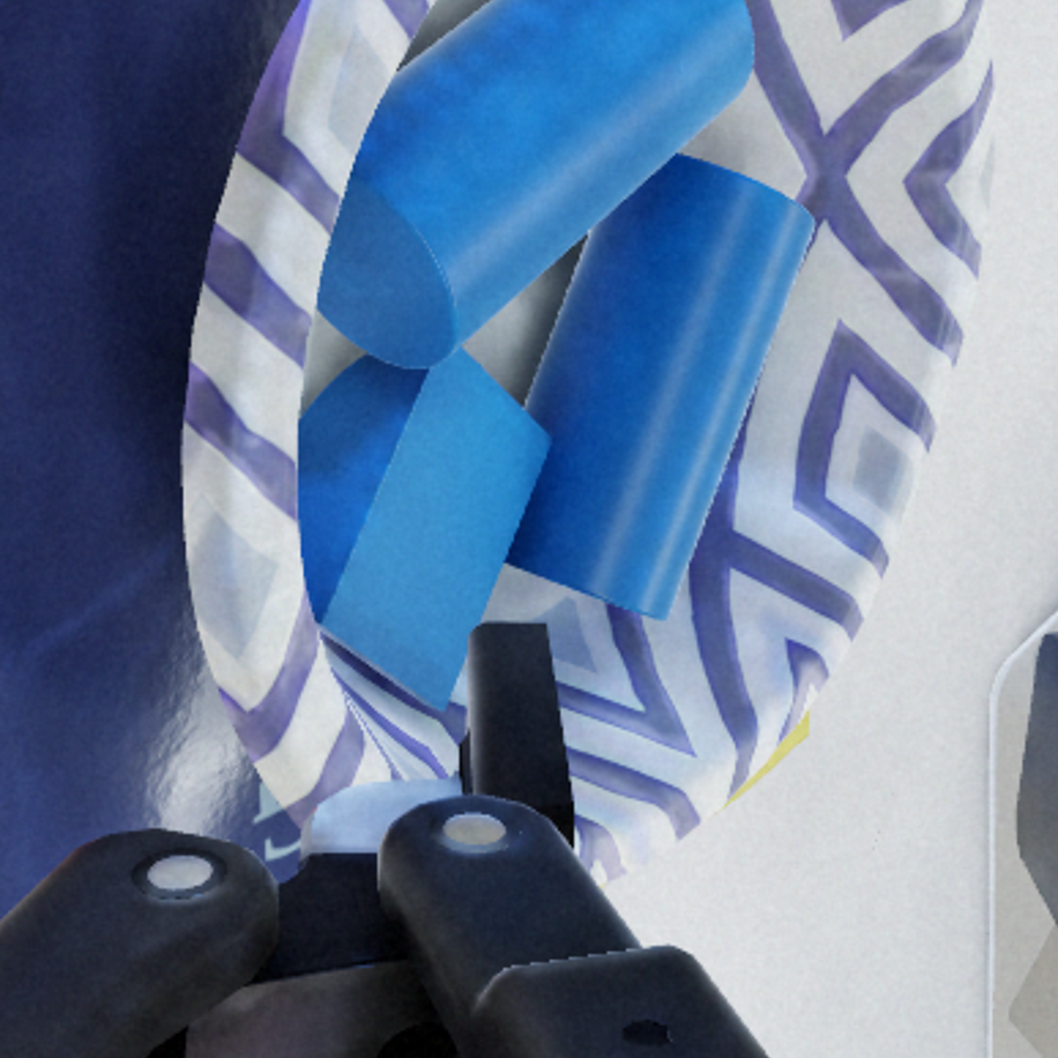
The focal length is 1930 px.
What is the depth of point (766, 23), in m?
0.273
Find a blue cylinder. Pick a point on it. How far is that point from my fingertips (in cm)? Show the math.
Where the fingertips would meet: at (779, 713), depth ≈ 17.4 cm
Blue cylinder: at (548, 129), depth ≈ 22.1 cm
Ahead = object depth − fingertip depth = 22.1 − 17.4 = 4.7 cm
Right of the fingertips ≈ -2.0 cm
Down from the fingertips ≈ -6.1 cm
Distance = √(ahead² + right² + down²) = √(4.7² + (-2.0)² + (-6.1)²) = 8.0 cm
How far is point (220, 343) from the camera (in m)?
0.186
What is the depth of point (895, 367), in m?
0.293
